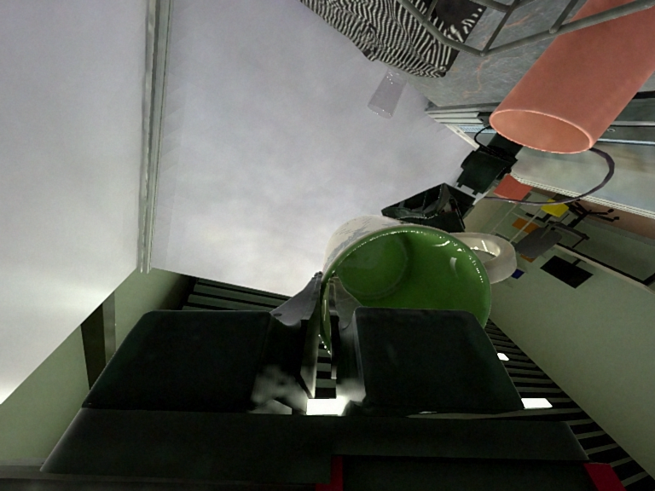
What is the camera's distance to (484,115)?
478 millimetres

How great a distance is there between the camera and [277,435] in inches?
0.85

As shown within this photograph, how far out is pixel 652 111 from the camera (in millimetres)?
271

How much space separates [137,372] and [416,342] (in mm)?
39

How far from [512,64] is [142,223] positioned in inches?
39.84

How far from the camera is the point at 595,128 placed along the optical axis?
0.16 m

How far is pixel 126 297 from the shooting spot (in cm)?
109.9

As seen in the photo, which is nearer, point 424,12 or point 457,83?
point 424,12

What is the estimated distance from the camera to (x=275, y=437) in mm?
21

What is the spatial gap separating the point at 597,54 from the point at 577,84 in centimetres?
2.0

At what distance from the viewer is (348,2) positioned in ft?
1.10

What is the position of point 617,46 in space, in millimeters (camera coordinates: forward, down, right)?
(145, -145, 210)

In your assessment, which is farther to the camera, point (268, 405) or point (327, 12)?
point (327, 12)

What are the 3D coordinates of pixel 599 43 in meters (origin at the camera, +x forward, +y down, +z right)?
(0.149, -0.151, 0.203)

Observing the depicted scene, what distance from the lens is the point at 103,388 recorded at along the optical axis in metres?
0.03

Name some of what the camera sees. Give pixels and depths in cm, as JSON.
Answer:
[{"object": "clear cup", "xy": [393, 77], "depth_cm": 50.7}, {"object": "grey wire dish rack", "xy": [554, 30], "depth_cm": 13.6}]

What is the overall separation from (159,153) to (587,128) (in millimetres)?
859

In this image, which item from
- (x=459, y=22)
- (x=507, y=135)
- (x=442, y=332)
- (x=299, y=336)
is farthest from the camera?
(x=459, y=22)
